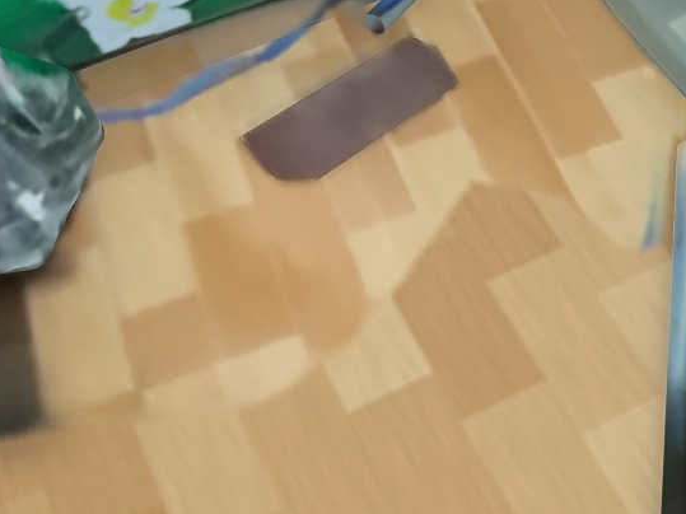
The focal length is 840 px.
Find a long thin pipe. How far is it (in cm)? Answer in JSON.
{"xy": [682, 421], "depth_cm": 69.4}
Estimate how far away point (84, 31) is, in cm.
82.9
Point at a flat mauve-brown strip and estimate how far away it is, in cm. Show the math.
Position in the image: (387, 87)
Opposite edges: (264, 167), (444, 58)
Span in the image = sqrt((444 - 264)**2 + (167 - 58)**2) = 210 px
Actual span ~ 22.7 cm
Distance from the camera = focal length * actual span / span in the image = 840 * 22.7 / 210 = 90.8 cm
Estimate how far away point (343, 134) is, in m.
0.842
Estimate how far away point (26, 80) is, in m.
0.739
